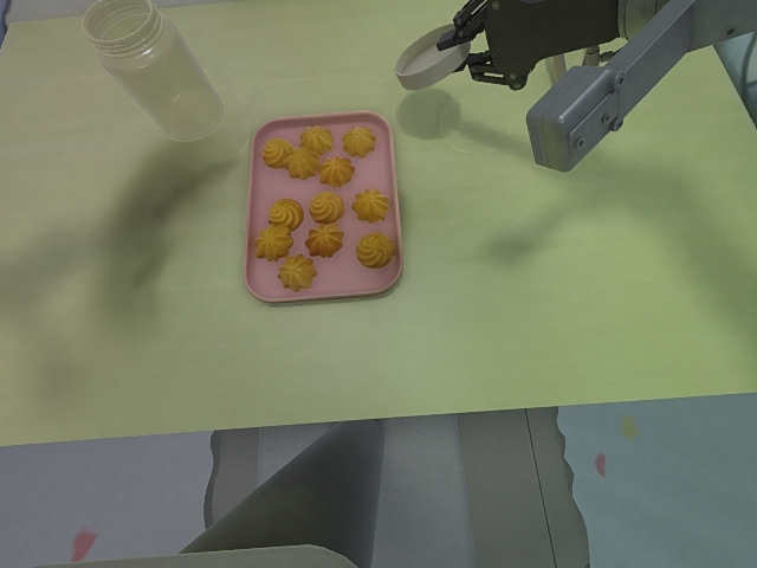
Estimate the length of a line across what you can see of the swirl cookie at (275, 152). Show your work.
Real size ≈ 3.7 cm
Edges: (269, 166), (282, 139)
Apparent size = √((282 − 269)² + (166 − 139)²) = 30 px
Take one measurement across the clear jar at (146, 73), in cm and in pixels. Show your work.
Real size ≈ 8.4 cm
Edges: (126, 92), (184, 39)
Apparent size = √((184 − 126)² + (92 − 39)²) = 79 px
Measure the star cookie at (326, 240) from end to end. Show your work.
Real size ≈ 3.8 cm
Edges: (306, 240), (341, 240)
Apparent size = 341 − 306 = 35 px
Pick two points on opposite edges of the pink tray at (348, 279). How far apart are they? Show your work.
Real size ≈ 17.3 cm
Edges: (247, 213), (398, 200)
Apparent size = √((398 − 247)² + (213 − 200)²) = 152 px
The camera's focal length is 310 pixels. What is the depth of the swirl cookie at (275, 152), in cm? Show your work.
Distance from the camera = focal length × real size ÷ apparent size = 310 × 3.7 ÷ 30 = 38.2 cm
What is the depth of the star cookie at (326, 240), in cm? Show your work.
Distance from the camera = focal length × real size ÷ apparent size = 310 × 3.8 ÷ 35 = 33.7 cm
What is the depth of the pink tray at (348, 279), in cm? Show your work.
Distance from the camera = focal length × real size ÷ apparent size = 310 × 17.3 ÷ 152 = 35.3 cm
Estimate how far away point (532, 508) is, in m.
0.895
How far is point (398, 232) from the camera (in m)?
0.340
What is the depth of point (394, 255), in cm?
34.1
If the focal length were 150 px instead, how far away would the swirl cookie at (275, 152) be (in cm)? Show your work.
Distance from the camera = focal length × real size ÷ apparent size = 150 × 3.7 ÷ 30 = 18.5 cm
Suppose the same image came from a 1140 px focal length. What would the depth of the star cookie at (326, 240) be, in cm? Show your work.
Distance from the camera = focal length × real size ÷ apparent size = 1140 × 3.8 ÷ 35 = 123.8 cm
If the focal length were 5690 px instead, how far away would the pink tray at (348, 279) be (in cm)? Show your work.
Distance from the camera = focal length × real size ÷ apparent size = 5690 × 17.3 ÷ 152 = 647.6 cm
